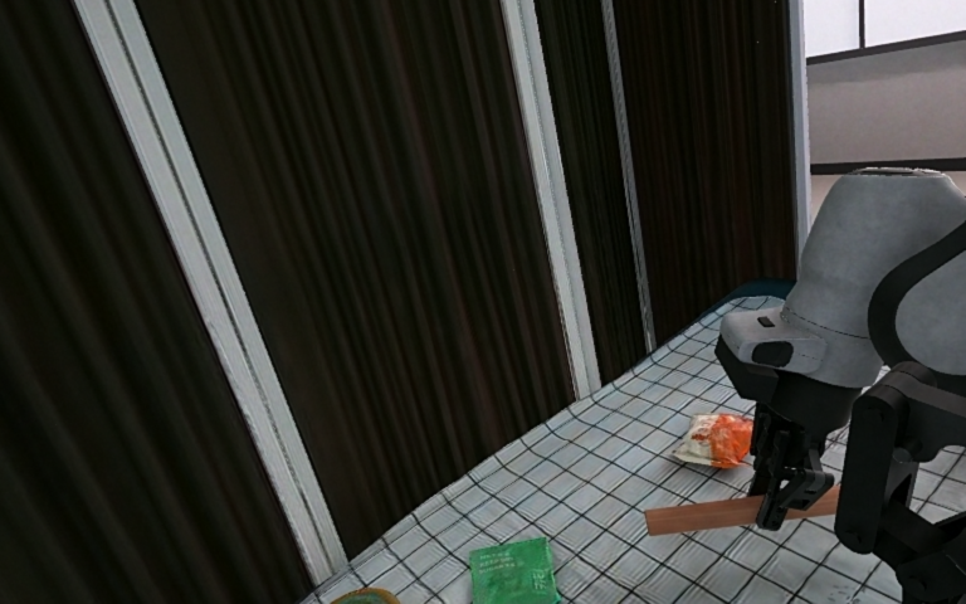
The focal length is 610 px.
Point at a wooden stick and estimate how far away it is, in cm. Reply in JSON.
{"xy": [732, 514], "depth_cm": 60.5}
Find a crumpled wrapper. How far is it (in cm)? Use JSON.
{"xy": [723, 444], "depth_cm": 74.5}
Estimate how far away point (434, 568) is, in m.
0.695
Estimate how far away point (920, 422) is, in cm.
17.0
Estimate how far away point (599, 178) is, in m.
1.158
